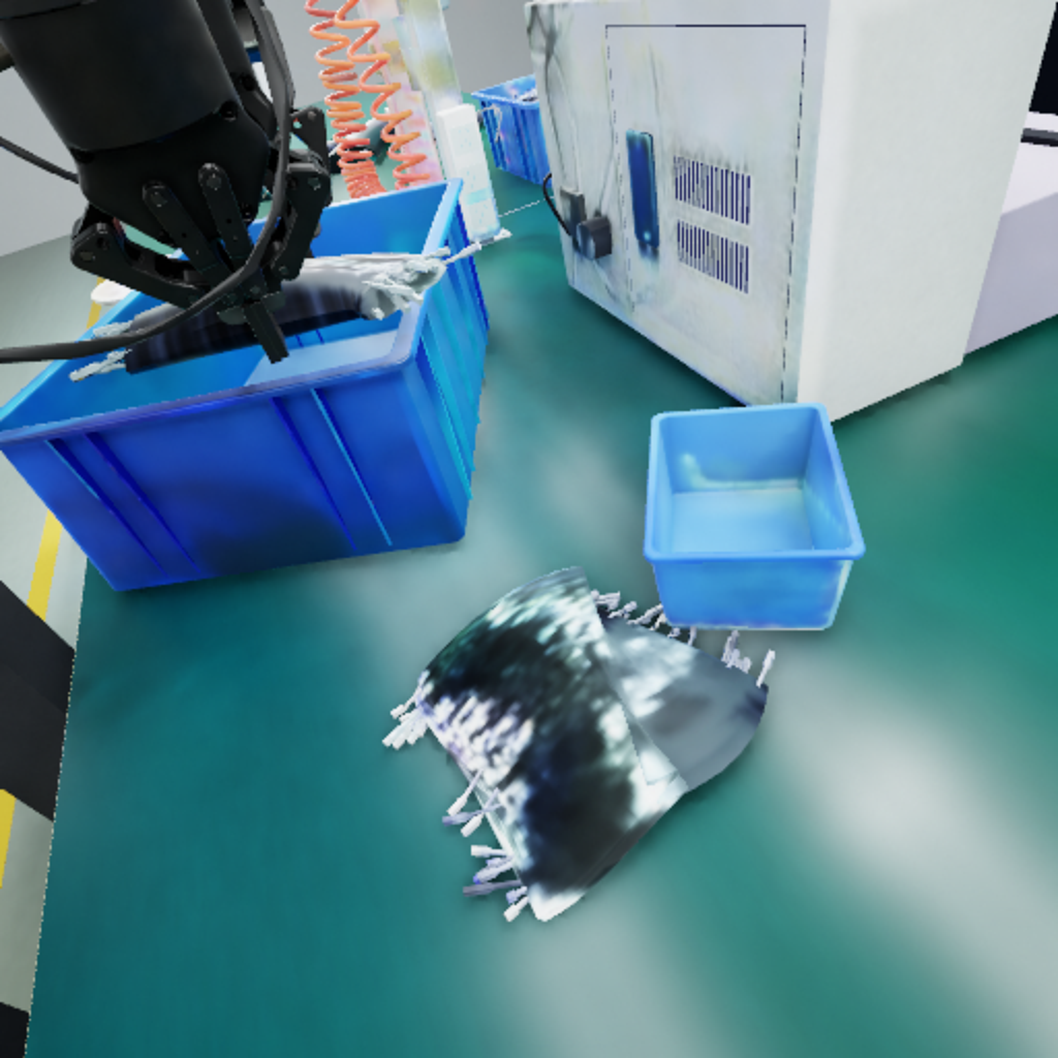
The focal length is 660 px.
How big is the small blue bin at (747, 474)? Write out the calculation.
True size ≈ 11.9 cm
Edge pixels: (644, 516), (857, 516)
Apparent size = 857 - 644 = 213 px
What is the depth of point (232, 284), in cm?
28.7
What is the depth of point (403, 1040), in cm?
29.7
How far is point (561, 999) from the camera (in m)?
0.30
